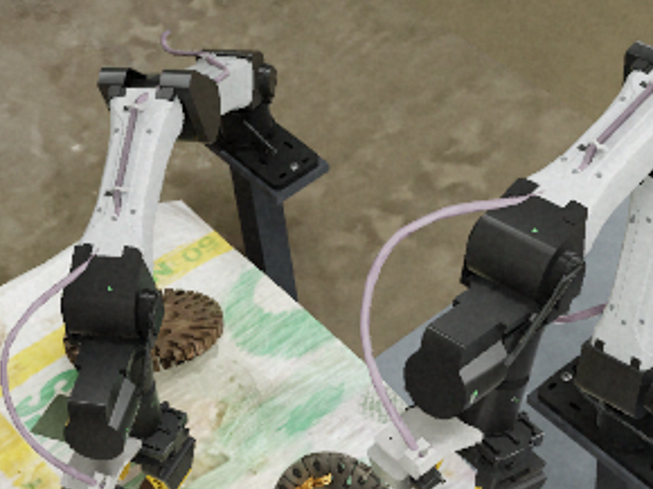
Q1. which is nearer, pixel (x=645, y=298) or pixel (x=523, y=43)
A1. Pixel (x=645, y=298).

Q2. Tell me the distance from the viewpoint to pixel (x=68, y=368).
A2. 1.80 meters.

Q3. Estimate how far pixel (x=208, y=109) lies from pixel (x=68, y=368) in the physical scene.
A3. 0.35 meters.

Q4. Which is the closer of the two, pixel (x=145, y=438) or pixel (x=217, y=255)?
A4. Pixel (x=145, y=438).

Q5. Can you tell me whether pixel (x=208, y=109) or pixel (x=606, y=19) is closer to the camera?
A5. Pixel (x=208, y=109).

